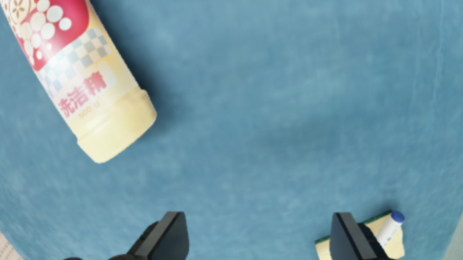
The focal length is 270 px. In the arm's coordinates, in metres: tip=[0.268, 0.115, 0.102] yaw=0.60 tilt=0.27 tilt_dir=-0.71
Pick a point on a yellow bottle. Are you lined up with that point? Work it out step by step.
Yellow bottle: pixel (110, 111)
Spot straight below the gripper: (253, 128)
Gap right in the image ≈ -0.085 m
Gap up in the image ≈ 0.040 m
Image right, in the arm's axes = (cos(yaw), sin(yaw)) = (cos(0.60), sin(0.60)) = (0.825, 0.565)
Image up, in the arm's axes = (-sin(yaw), cos(yaw)) = (-0.565, 0.825)
Move = gap right × image right + gap up × image up = -0.085 × (0.825, 0.565) + 0.040 × (-0.565, 0.825) = (-0.093, -0.015) m
New position = tip + move = (0.268, 0.115) + (-0.093, -0.015) = (0.175, 0.100) m
Length of the move = √((-0.093)² + (-0.015)²) = 0.094 m
Lined up (within 0.02 m)? 0.094 ≥ 0.02, so no
